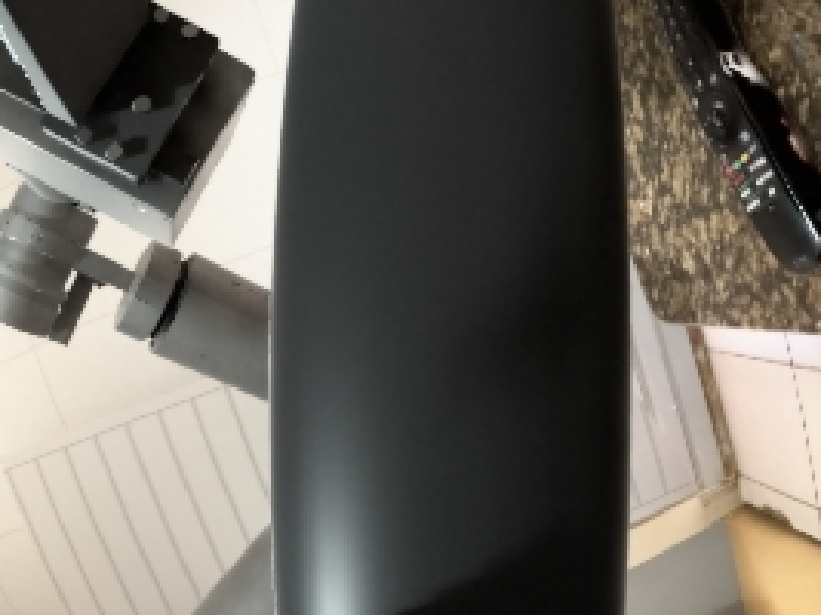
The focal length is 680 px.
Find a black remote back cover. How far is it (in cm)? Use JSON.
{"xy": [413, 312], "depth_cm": 6.1}
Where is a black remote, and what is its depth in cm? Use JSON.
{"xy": [727, 103], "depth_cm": 30.5}
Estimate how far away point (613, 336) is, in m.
0.065
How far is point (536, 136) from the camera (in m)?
0.063
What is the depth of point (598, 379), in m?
0.064
